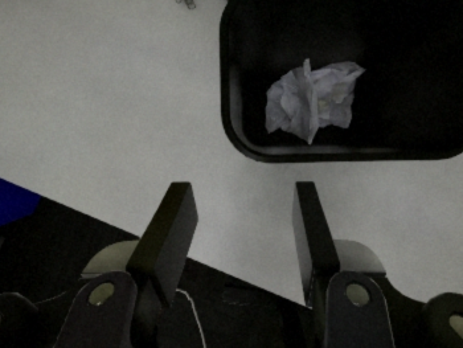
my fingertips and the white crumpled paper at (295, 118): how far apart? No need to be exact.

20 centimeters

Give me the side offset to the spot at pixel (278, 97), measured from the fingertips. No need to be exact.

3 centimeters to the right

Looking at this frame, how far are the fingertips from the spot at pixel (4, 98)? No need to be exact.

41 centimeters

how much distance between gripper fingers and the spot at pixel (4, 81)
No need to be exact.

42 centimeters

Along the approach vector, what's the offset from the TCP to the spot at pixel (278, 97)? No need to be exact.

21 centimeters

